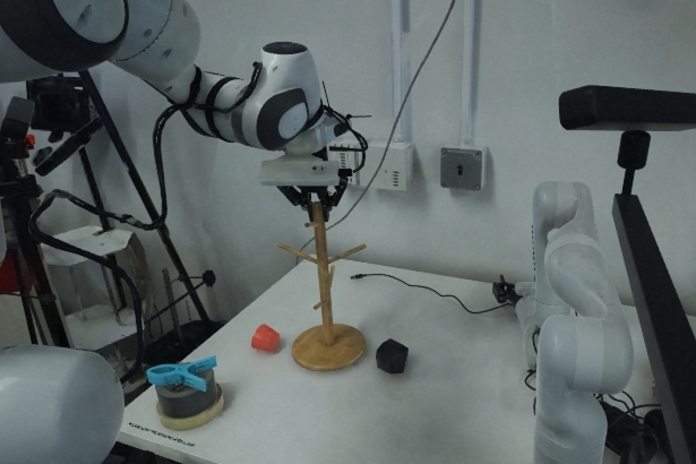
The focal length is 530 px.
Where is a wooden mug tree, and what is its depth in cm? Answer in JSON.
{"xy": [320, 346], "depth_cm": 116.5}
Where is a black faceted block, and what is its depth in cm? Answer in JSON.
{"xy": [389, 355], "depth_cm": 107.5}
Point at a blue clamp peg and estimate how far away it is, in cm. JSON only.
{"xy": [165, 370], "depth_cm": 99.4}
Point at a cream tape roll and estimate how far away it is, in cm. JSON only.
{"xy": [165, 420], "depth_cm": 95.9}
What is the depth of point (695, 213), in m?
1.217
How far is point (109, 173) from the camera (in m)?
1.792
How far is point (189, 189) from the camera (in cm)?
170.0
